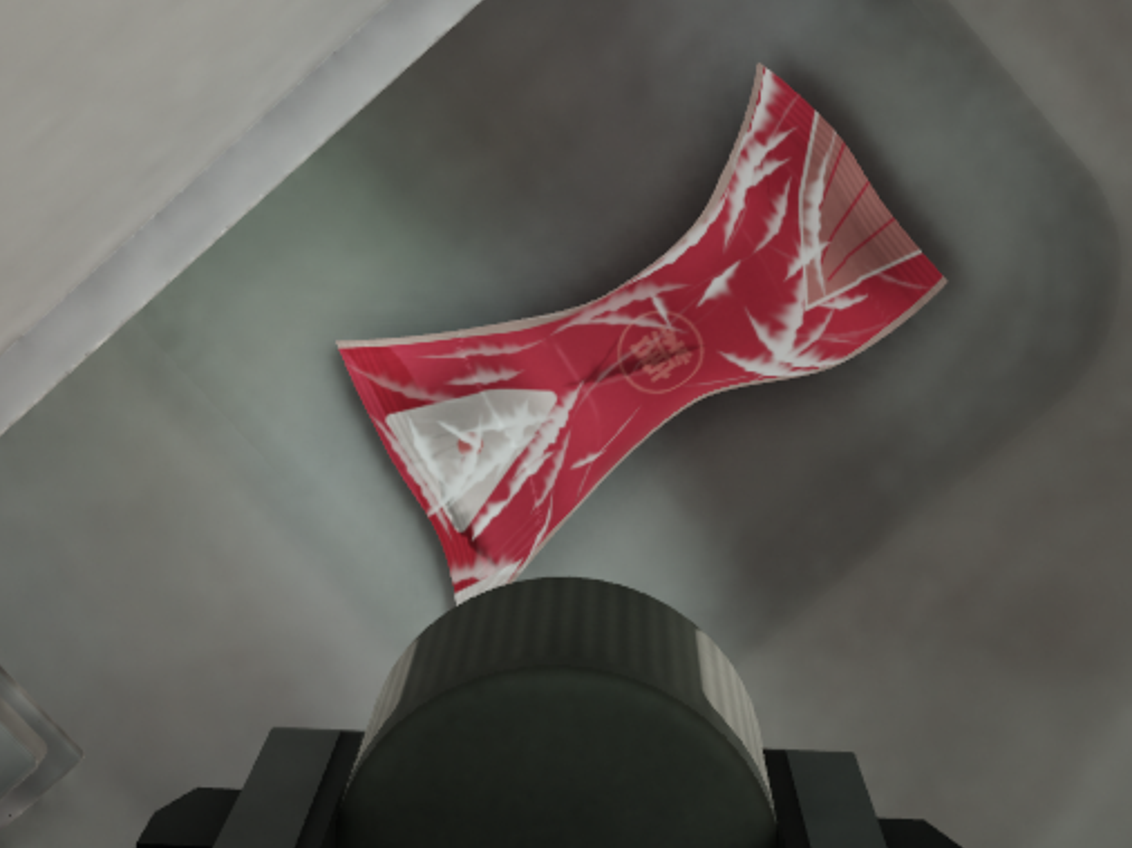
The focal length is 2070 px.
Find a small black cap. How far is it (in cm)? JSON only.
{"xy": [587, 721], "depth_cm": 13.5}
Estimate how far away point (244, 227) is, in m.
0.325
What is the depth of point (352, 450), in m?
0.332
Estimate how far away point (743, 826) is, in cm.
13.7
